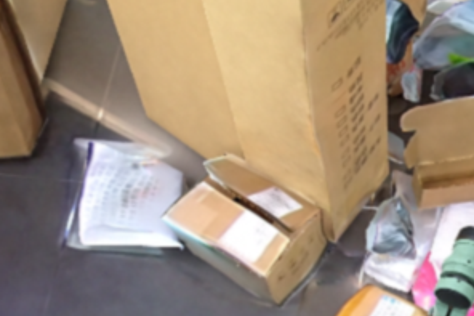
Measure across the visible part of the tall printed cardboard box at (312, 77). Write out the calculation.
Real span ≈ 27.1 cm
Edge pixels: (222, 79), (385, 76)
Apparent span = √((385 - 222)² + (79 - 76)²) = 163 px
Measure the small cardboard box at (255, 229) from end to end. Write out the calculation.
Real span ≈ 28.2 cm
Edge pixels: (192, 186), (316, 272)
Apparent span = √((316 - 192)² + (272 - 186)²) = 151 px
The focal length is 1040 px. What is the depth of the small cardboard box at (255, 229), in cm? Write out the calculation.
Depth = focal length · real span / apparent span = 1040 · 28.2 / 151 = 194.2 cm
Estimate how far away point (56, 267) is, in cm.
205.1
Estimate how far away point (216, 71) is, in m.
1.746
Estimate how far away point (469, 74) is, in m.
1.944
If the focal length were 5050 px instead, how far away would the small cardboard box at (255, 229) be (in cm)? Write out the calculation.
Depth = focal length · real span / apparent span = 5050 · 28.2 / 151 = 943.1 cm
